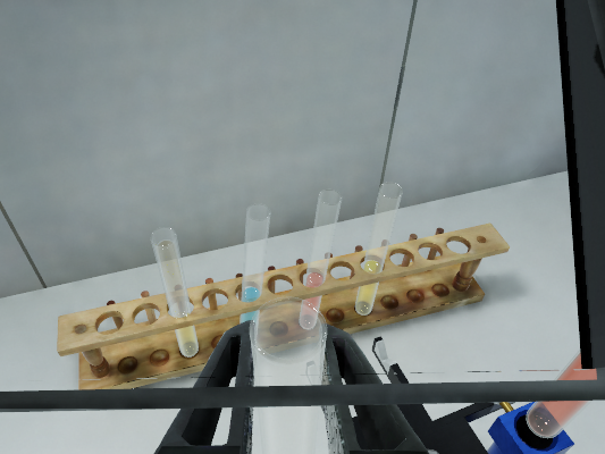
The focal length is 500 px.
Say the depth of the surface at (337,145).
21.4 in
Find the distance between the surface at (482,429) and the camera.
17.5 in
The test tube at pixel (164,242) is less than 6 in from camera, true?
No
Compare the depth of the surface at (538,98) and the surface at (2,430); which is closer to the camera?
The surface at (2,430)
How far does the camera sit from the surface at (439,310)?
20.8 in
Distance of the surface at (320,89) from the lens?
19.2 in
